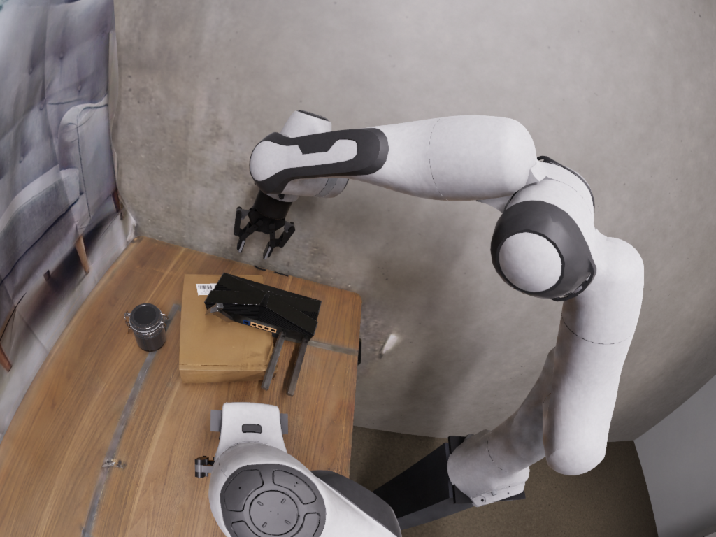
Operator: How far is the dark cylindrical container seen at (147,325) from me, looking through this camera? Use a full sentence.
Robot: The distance between the lens and the dark cylindrical container seen at (147,325) is 24.3 inches.
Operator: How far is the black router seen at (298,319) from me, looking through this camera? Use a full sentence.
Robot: The distance between the lens and the black router seen at (298,319) is 29.7 inches.
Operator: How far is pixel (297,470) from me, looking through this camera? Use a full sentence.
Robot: The distance between the lens and pixel (297,470) is 7.8 inches.
